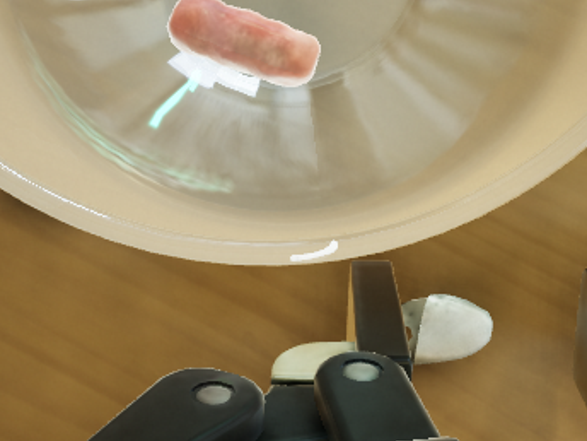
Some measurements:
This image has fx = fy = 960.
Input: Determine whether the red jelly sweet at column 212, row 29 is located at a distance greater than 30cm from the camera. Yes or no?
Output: no
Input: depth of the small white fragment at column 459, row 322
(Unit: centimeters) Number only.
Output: 17.7
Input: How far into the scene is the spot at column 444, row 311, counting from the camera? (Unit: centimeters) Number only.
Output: 17.6
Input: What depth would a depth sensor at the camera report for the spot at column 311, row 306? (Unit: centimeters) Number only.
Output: 18.2
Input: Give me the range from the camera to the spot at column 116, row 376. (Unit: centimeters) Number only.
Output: 18.5
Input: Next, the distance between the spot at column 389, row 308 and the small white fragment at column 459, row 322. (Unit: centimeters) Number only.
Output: 3.7
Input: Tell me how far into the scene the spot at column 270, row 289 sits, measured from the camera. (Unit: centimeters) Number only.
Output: 18.2
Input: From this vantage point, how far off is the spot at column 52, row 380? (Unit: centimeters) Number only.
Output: 18.6
